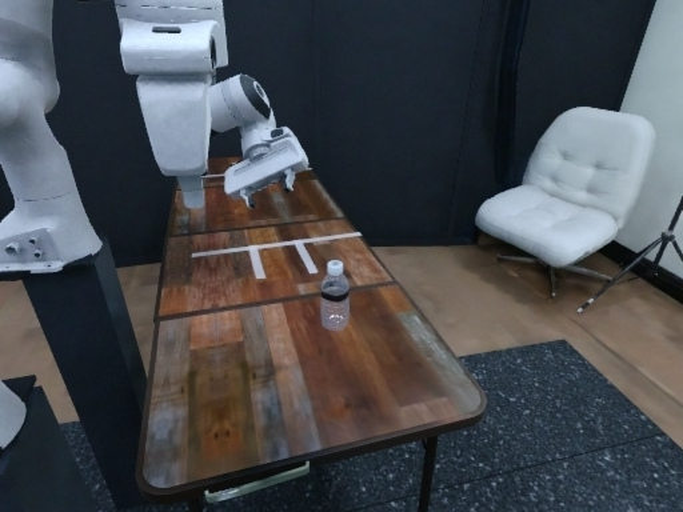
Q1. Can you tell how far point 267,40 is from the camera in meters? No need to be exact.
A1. I'd estimate 2.1 metres.

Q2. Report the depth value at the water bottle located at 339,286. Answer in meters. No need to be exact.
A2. 0.9 metres.

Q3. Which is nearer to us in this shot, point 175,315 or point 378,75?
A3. Point 175,315 is the nearer one.

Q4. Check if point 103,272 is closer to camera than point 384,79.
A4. yes

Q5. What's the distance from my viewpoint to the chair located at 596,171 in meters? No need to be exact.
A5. It's roughly 2.1 metres from the lens.

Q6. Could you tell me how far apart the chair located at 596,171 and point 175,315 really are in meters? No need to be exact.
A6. Close to 2.0 metres.

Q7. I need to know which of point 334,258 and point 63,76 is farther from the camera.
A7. The farther one is point 63,76.

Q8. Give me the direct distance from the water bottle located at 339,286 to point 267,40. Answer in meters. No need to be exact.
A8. I'd say 1.7 metres.

